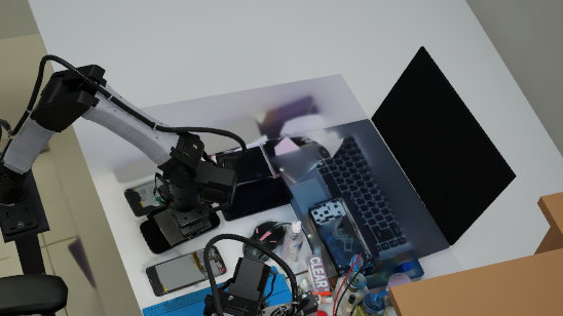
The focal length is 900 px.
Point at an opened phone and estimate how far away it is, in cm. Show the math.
Pixel: (173, 281)
Endpoints: (174, 258), (184, 288)
Apparent size = √((184 - 174)² + (288 - 258)²) = 32 px
True size ≈ 6.7 cm
Depth = focal length × true size / apparent size = 900 × 6.7 / 32 = 188.4 cm
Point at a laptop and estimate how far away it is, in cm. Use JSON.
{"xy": [408, 119], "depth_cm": 198.2}
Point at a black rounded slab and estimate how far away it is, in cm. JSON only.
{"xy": [153, 243], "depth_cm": 185.3}
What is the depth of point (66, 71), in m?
1.607
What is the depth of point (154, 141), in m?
1.601
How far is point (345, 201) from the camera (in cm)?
194.3
